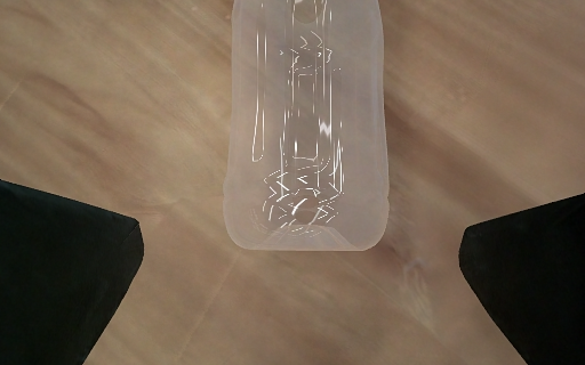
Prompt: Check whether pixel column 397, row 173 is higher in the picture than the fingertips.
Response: Yes.

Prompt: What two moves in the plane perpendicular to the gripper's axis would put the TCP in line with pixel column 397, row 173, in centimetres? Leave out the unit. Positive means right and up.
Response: +4.7, -2.1

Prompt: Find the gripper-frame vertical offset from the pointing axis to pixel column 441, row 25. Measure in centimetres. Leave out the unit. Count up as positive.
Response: +4.0

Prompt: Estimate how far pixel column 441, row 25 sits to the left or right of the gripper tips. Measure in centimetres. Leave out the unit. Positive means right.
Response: +7.4

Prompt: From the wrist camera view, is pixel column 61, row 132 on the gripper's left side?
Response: Yes.

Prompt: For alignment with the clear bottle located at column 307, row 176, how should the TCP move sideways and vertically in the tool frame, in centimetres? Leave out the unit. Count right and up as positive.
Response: +0.2, +0.6

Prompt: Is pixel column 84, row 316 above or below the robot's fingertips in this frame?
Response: Below.

